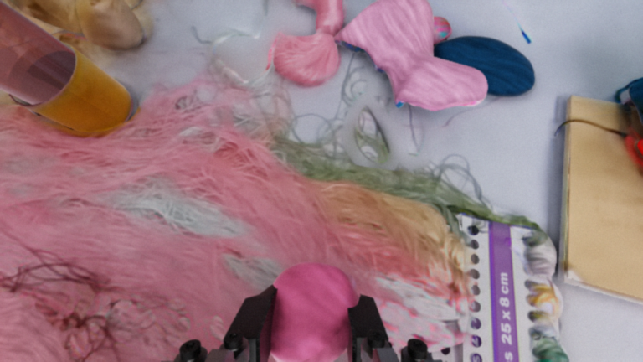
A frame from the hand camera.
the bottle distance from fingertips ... 308 millimeters
